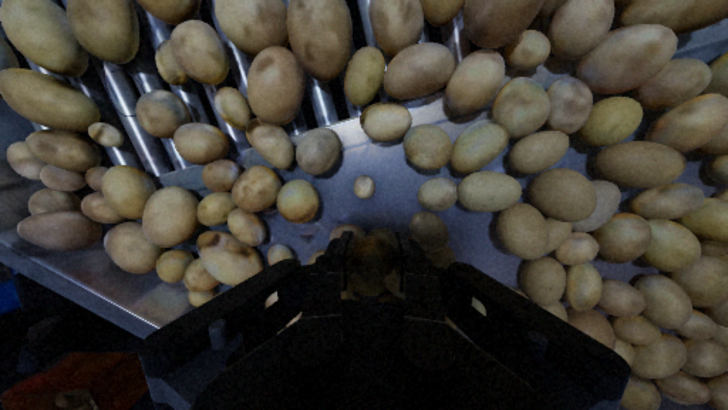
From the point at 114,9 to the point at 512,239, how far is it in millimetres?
351

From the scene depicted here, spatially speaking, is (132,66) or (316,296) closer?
(316,296)

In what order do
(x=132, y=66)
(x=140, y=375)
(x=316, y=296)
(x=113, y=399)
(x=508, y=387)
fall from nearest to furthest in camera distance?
(x=508, y=387) < (x=316, y=296) < (x=132, y=66) < (x=113, y=399) < (x=140, y=375)

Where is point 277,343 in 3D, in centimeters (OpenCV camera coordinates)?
(-2.5, 4.0, 6.6)

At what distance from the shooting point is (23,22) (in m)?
0.169

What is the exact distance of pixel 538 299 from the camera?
20.8cm

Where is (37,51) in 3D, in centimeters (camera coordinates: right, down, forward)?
(-24.8, -11.6, 17.4)

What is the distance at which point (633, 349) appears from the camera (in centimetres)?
22.6

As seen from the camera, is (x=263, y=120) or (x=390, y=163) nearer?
(x=263, y=120)

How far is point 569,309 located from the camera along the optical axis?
0.761 feet

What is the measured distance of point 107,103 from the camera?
0.227 metres

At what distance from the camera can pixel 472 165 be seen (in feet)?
0.578

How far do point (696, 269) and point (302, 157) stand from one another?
1.152 feet

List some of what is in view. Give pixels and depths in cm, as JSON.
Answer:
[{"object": "large brown potato", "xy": [33, 228], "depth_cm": 19.6}]

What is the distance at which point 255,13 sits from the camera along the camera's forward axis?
6.28 inches

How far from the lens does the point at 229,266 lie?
0.710 ft

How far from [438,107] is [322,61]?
103 mm

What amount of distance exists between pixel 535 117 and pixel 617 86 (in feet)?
0.192
